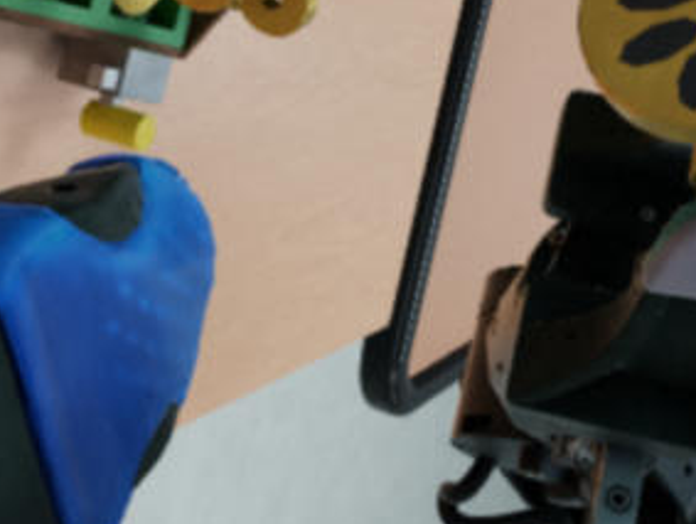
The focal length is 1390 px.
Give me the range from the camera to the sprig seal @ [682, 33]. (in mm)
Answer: Its depth is about 193 mm.
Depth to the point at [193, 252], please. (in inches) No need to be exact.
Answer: Approximately 4 in.
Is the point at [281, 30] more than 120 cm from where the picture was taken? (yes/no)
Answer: No
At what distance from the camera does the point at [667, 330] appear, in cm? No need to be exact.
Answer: That's 28 cm.
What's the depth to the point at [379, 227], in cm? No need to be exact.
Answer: The depth is 81 cm.
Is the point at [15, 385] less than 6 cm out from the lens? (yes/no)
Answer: No
